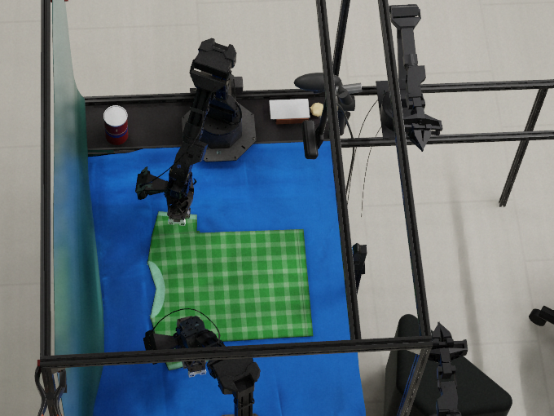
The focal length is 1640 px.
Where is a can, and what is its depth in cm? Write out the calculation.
Position in the image: (114, 126)
Endpoints: (104, 125), (127, 125)
Size in pixels = 127 - 104 = 23 px
Physical size ≈ 6.5 cm
Distance = focal length * physical size / size in pixels = 1640 * 6.5 / 23 = 463.5 cm
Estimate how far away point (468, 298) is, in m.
5.204
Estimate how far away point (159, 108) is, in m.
4.676
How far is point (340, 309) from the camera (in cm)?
436.8
